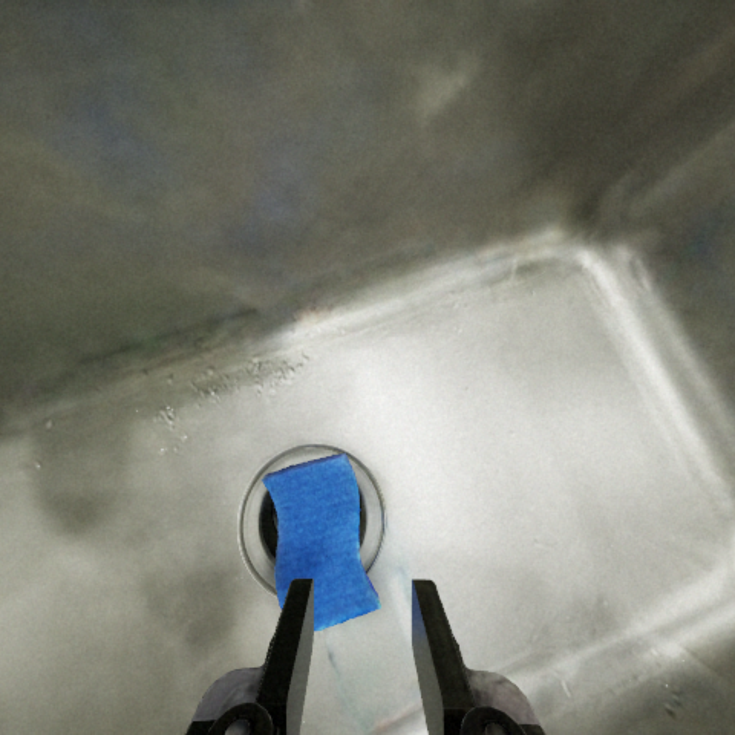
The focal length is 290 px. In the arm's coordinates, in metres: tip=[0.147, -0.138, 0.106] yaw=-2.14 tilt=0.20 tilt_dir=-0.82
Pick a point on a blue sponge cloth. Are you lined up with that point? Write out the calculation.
Blue sponge cloth: pixel (316, 507)
Going straight down, the gripper lands at: (350, 504)
Offset right in the image ~ -0.027 m
Offset up in the image ~ -0.003 m
Image right, in the arm's axes = (cos(yaw), sin(yaw)) = (cos(-2.14), sin(-2.14)) = (-0.539, -0.842)
Image up, in the arm's axes = (-sin(yaw), cos(yaw)) = (0.842, -0.539)
Move = offset right * image right + offset up * image up = -0.027 * (-0.539, -0.842) + (-0.003) * (0.842, -0.539) = (0.012, 0.024) m
Target = tip + move = (0.147, -0.138) + (0.012, 0.024) = (0.159, -0.114) m
Length of the move = sqrt(0.012**2 + 0.024**2) = 0.027 m
Lined up (within 0.02 m)? 0.027 >= 0.02, so no
